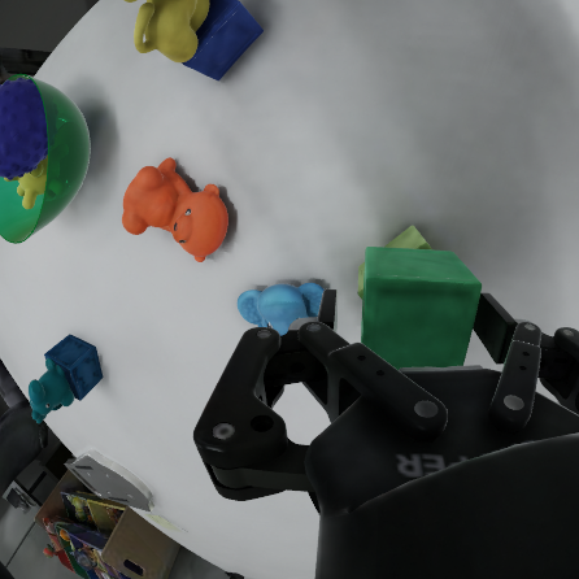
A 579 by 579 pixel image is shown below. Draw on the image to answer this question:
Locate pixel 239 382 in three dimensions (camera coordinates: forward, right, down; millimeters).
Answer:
(90, -15, 27)

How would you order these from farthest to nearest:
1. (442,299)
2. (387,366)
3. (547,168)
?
(547,168), (442,299), (387,366)

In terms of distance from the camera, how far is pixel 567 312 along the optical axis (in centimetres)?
21.4

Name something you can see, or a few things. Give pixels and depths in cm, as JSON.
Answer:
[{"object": "blue cube", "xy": [221, 27], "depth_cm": 15.0}, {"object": "purple ball", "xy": [3, 144], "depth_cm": 14.7}, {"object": "orange toy", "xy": [191, 212], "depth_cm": 21.9}, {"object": "dark blue block", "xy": [78, 356], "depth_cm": 33.0}, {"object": "green bowl", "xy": [65, 175], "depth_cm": 20.2}]

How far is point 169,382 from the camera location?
34.5cm

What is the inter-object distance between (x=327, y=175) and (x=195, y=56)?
0.422ft

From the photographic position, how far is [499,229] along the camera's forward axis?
20.5cm

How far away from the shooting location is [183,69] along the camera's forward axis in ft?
0.680

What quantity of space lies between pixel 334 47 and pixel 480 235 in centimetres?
18.4

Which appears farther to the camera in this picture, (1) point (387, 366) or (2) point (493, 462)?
(1) point (387, 366)

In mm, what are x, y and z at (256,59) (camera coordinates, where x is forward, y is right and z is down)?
(195, -31, -174)

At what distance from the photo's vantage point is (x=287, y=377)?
117 millimetres

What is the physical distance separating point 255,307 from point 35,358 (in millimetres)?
463

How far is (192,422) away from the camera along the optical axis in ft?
1.204

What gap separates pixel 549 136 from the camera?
0.165 m

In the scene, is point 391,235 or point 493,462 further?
point 391,235

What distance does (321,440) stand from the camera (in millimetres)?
71

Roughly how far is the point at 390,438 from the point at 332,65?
0.232 metres
